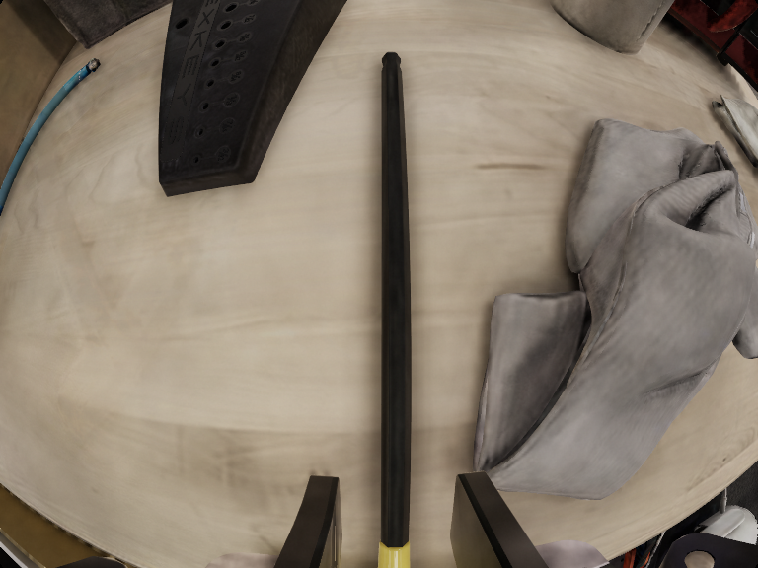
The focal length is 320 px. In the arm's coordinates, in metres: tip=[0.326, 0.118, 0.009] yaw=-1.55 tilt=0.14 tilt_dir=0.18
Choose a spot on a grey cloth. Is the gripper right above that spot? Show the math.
Grey cloth: pixel (563, 383)
Going straight down, the gripper lands at: (394, 455)
Offset right in the image ~ 0.073 m
Offset up in the image ~ 0.022 m
Image right, in the arm's axes = (cos(yaw), sin(yaw)) = (cos(-1.55), sin(-1.55)) = (0.021, -1.000)
Image up, in the arm's axes = (-sin(yaw), cos(yaw)) = (1.000, 0.021)
Move = offset right * image right + offset up * image up = 0.073 * (0.021, -1.000) + 0.022 * (1.000, 0.021) = (0.024, -0.073) m
New position = tip + move = (0.326, 0.118) + (0.024, -0.073) = (0.350, 0.045) m
Distance to move = sqrt(0.024**2 + (-0.073)**2) = 0.077 m
Lined up (within 0.02 m)? 0.077 >= 0.02, so no
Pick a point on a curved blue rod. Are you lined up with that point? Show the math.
Curved blue rod: pixel (96, 63)
Going straight down, the gripper lands at: (394, 455)
Offset right in the image ~ -0.295 m
Offset up in the image ~ 0.300 m
Image right, in the arm's axes = (cos(yaw), sin(yaw)) = (cos(-1.55), sin(-1.55)) = (0.021, -1.000)
Image up, in the arm's axes = (-sin(yaw), cos(yaw)) = (1.000, 0.021)
Move = offset right * image right + offset up * image up = -0.295 * (0.021, -1.000) + 0.300 * (1.000, 0.021) = (0.294, 0.301) m
New position = tip + move = (0.326, 0.118) + (0.294, 0.301) = (0.620, 0.419) m
Distance to move = sqrt(0.294**2 + 0.301**2) = 0.421 m
Lined up (within 0.02 m)? 0.421 >= 0.02, so no
